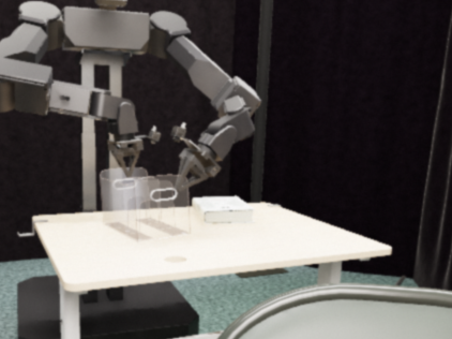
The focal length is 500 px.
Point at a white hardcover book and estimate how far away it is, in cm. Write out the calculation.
Position in the image: (227, 215)
Edge pixels: (196, 210), (254, 209)
Apparent size = √((254 − 196)² + (210 − 209)²) = 58 px
Real size ≈ 18.0 cm
Distance from the camera = focal length × real size / apparent size = 500 × 18.0 / 58 = 155.2 cm
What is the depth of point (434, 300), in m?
0.555
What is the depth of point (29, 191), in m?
3.006
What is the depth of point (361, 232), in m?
2.947
